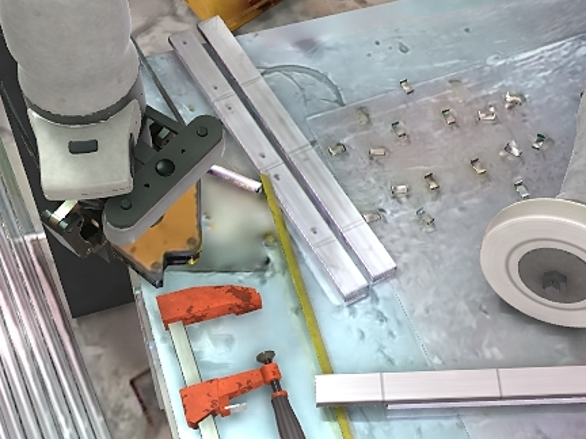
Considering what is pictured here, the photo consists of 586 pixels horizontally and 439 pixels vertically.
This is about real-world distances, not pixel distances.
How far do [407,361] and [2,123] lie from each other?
1415mm

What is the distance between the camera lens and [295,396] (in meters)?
0.962

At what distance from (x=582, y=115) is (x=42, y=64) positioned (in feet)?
1.734

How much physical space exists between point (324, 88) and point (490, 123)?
0.172 m

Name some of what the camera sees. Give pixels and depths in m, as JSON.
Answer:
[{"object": "power polisher", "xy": [550, 264], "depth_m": 0.934}, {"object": "long yellow strip", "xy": [326, 365], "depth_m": 0.972}, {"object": "orange bar clamp", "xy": [185, 305], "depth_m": 0.986}]

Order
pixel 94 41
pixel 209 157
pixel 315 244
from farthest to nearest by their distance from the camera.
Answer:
pixel 315 244 > pixel 209 157 > pixel 94 41

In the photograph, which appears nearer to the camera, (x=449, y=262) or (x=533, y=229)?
(x=533, y=229)

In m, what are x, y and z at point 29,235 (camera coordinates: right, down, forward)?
(-0.475, 0.028, 2.038)

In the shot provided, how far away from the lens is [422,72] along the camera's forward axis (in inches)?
45.68

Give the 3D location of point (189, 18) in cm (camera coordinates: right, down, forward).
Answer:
(-21.7, -42.2, 234.7)

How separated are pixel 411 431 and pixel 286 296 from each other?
167mm

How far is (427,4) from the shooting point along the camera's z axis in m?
1.213

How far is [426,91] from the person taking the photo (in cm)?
114.5

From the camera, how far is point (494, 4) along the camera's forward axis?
1214 millimetres

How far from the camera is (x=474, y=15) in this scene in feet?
3.953

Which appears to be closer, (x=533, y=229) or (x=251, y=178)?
(x=533, y=229)

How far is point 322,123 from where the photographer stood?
1121mm

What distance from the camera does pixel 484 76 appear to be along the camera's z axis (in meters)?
1.157
